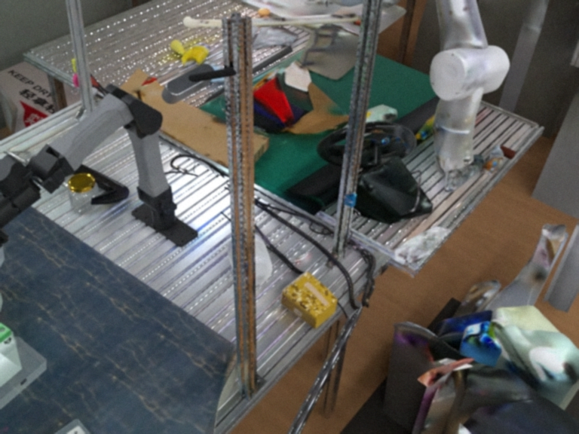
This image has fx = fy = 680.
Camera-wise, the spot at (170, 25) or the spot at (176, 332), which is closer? The spot at (176, 332).
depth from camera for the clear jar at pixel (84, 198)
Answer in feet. 6.0 ft.
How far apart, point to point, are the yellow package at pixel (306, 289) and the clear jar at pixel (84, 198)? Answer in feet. 2.2 ft.
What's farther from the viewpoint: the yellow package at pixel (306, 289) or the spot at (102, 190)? The spot at (102, 190).
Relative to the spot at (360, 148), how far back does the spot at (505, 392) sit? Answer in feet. 1.0 ft.
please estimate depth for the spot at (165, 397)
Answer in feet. 4.8 ft.
